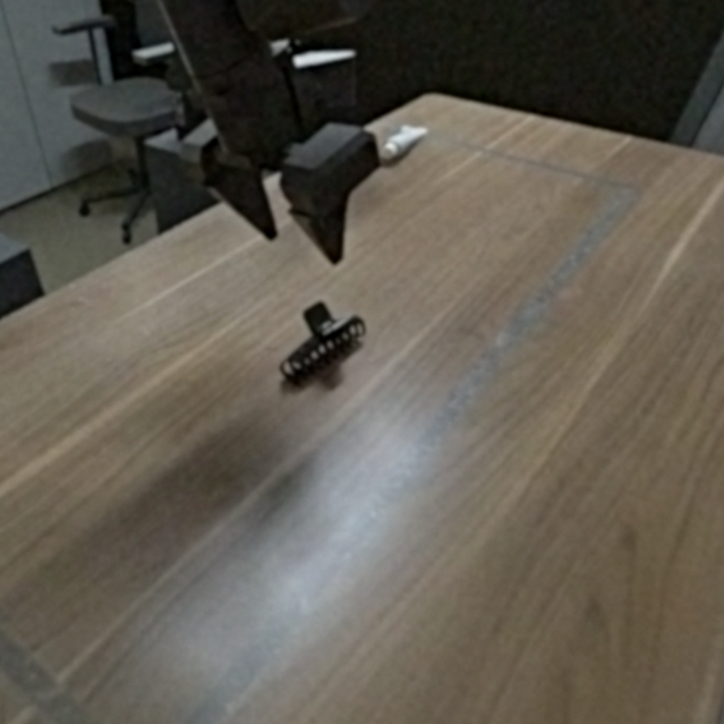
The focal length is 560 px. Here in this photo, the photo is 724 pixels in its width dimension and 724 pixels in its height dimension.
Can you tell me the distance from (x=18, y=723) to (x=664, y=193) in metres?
1.062

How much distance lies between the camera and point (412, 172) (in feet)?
3.286

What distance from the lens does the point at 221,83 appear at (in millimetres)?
392

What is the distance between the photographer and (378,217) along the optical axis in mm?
867

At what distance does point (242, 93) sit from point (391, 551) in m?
0.338

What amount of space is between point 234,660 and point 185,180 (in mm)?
893

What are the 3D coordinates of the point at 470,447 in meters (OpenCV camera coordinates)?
(0.084, 0.089, 0.526)

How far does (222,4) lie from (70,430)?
0.345 meters

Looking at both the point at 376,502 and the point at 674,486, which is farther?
the point at 674,486

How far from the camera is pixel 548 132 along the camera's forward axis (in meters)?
1.185

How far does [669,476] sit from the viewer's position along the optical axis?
530 millimetres

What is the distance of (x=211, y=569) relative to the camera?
38.5cm

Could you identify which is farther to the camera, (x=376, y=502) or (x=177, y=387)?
(x=177, y=387)

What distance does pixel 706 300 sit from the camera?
76.9cm

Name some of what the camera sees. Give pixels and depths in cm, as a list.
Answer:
- black hair clip [321, 336]: 56.2 cm

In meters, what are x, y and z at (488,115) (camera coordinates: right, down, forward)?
(0.197, -0.428, 1.236)

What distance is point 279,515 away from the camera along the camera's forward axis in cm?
43.4
